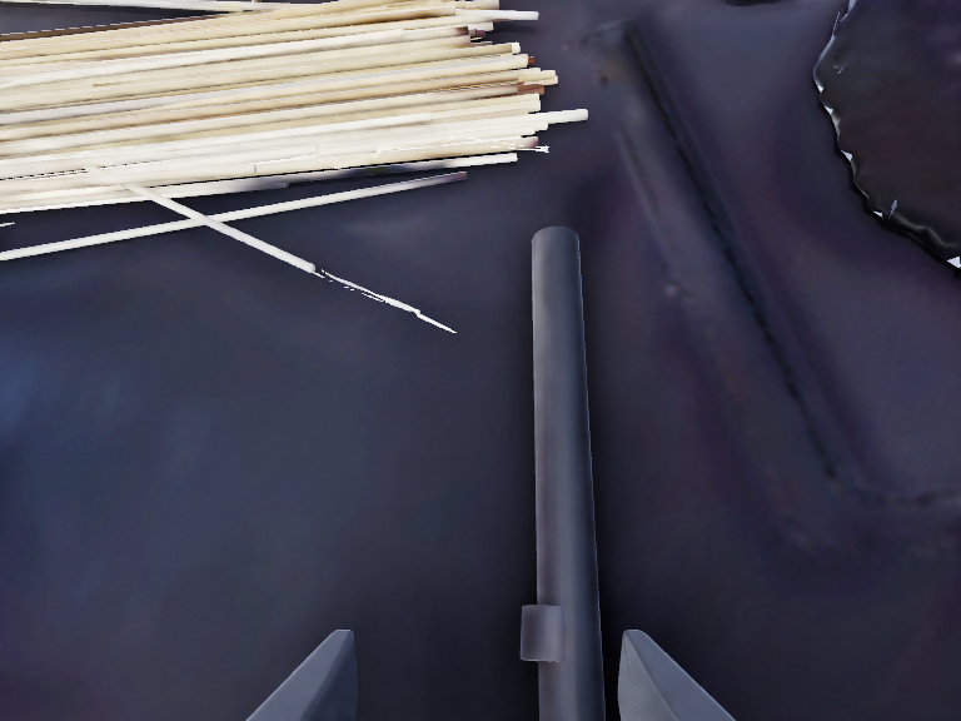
the black rod at <563, 465> side relative to gripper (left/right): Right.
point <845, 407> relative to gripper: 8.6 centimetres right, 1.8 centimetres up and 5.8 centimetres forward.
sideways and up-down gripper shift to the thin beige stick at <458, 94>: 0.8 centimetres left and 9.0 centimetres up.
EE-frame vertical error the black rod at <563, 465>: 1.4 centimetres up.
distance, fingertips to point <61, 205>: 17.2 centimetres.
point <51, 495> left/right from fingers: 10.1 centimetres left.
